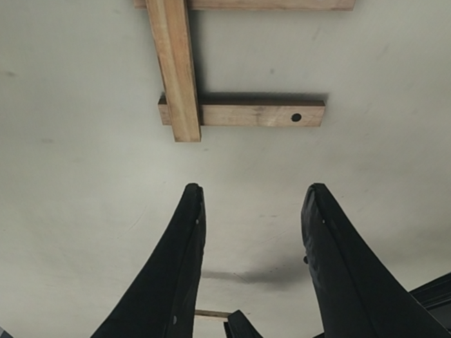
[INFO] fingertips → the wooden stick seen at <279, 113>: 3 in
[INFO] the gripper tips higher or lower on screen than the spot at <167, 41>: lower
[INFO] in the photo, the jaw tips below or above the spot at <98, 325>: above
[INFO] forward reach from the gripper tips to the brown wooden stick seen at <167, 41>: 3 in
